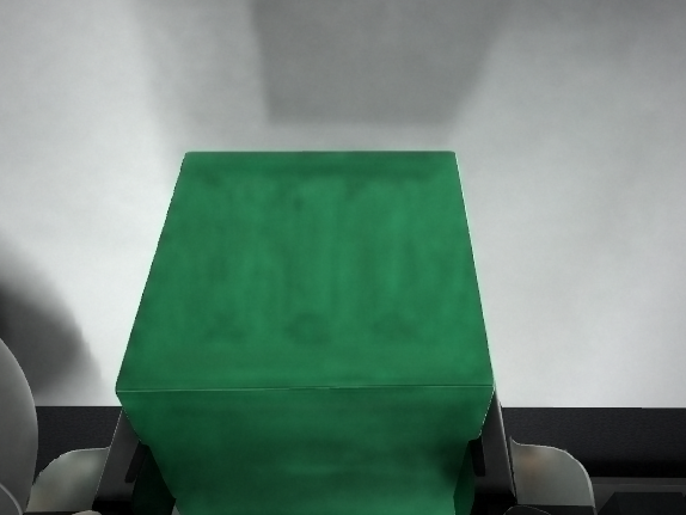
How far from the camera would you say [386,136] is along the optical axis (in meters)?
0.196

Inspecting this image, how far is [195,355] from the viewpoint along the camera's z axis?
95 mm

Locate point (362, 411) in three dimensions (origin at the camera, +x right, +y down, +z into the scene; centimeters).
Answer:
(0.3, 2.3, 9.6)

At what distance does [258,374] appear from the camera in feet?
0.302

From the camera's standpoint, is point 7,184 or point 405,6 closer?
point 405,6

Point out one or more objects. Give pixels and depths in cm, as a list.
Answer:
- green cube (281, 379): 9.2 cm

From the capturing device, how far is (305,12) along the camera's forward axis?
0.165 metres

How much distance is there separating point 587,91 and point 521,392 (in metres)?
0.177

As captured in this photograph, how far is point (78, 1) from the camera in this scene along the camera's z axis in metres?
0.164

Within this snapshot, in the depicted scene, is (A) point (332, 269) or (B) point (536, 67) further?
(B) point (536, 67)

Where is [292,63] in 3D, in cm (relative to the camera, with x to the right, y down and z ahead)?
(-1.4, -5.5, 17.7)

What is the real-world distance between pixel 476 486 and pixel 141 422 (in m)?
0.051

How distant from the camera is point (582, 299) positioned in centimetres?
25.8

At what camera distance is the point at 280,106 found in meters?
0.188

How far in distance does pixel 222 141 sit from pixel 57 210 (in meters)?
0.069

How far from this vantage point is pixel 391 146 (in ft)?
0.652

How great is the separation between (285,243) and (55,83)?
0.373 ft

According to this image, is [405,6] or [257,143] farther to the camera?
[257,143]
